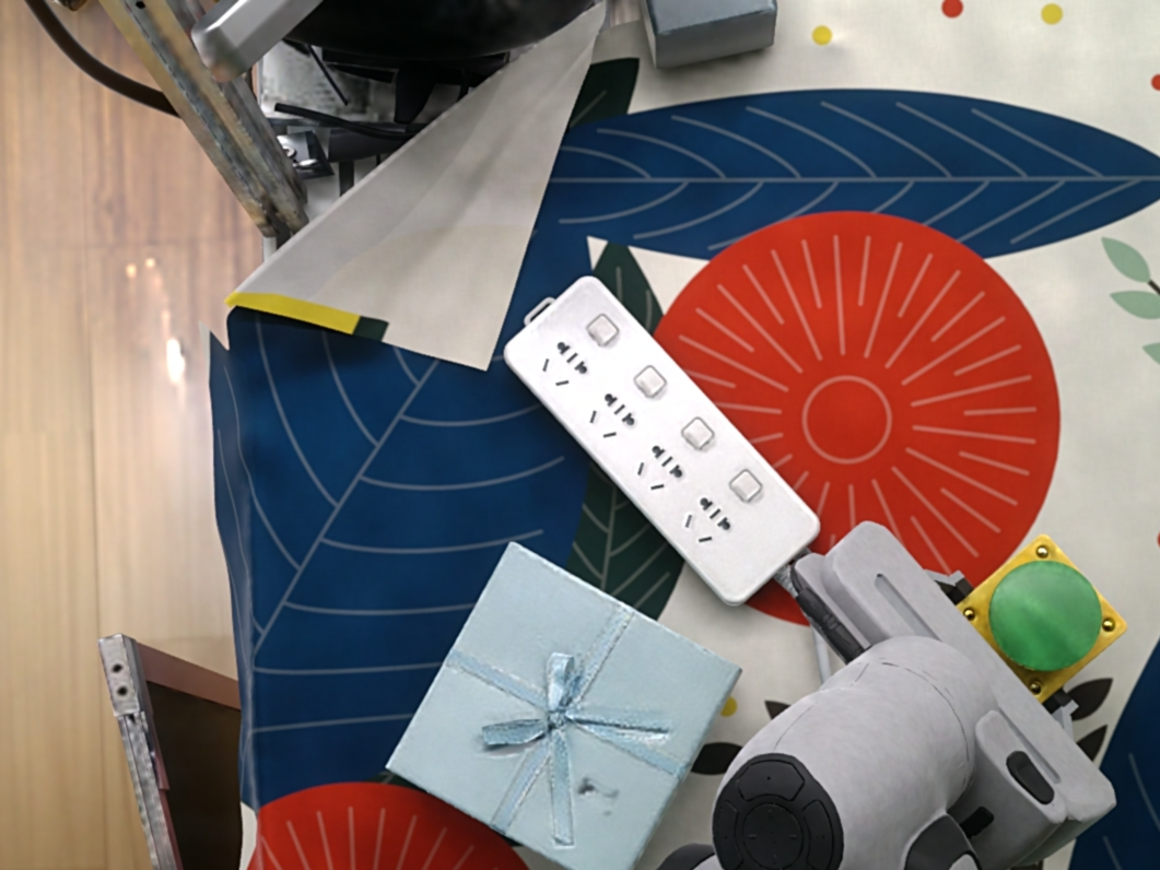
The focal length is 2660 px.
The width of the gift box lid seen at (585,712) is 0.15 m.
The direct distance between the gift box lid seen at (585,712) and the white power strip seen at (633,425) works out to 0.18 m.
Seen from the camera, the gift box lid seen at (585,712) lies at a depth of 1.51 m.
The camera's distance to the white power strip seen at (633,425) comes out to 1.57 m.
